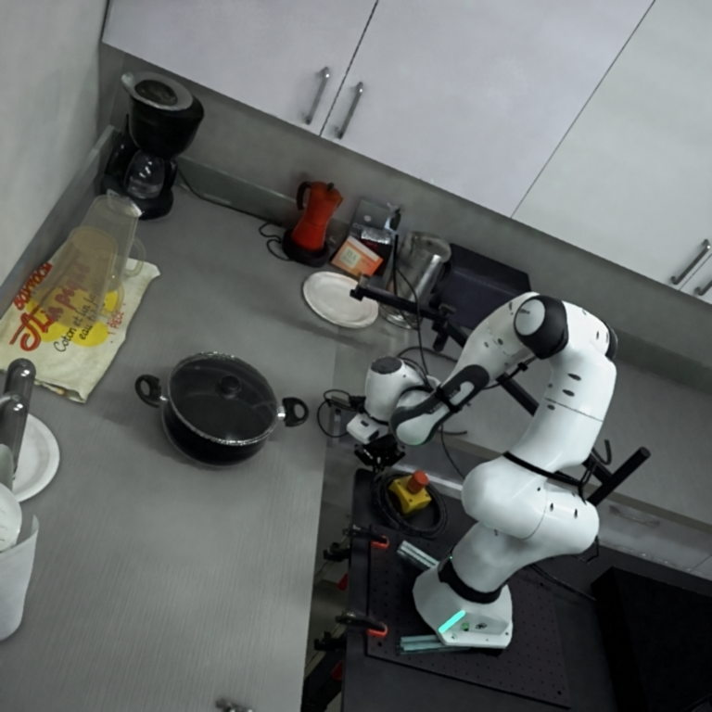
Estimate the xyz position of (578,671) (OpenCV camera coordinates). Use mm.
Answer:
(476, 676, 1631)

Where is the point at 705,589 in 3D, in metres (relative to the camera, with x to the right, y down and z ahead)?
(0.917, 0.611, 1.995)

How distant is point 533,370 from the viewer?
7.817ft

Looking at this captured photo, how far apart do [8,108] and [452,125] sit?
37.86 inches

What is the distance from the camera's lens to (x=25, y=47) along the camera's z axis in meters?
1.200

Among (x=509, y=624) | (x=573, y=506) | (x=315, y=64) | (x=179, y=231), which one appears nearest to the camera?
(x=573, y=506)

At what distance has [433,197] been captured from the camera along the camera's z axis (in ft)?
7.498

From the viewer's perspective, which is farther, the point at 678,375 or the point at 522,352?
the point at 678,375

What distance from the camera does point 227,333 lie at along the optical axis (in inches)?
75.81

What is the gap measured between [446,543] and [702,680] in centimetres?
61.1

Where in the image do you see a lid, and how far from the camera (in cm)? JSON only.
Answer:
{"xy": [235, 389], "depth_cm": 158.3}

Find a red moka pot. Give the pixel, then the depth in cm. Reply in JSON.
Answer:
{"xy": [317, 198], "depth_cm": 213.7}

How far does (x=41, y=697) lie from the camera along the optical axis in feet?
3.866

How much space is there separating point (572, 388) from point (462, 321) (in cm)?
107.5

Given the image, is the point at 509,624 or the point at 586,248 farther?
the point at 586,248

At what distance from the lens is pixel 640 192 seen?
6.087 feet

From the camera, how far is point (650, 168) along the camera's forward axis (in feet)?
5.946

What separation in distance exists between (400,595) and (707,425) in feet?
5.014

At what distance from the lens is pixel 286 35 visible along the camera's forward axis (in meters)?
1.650
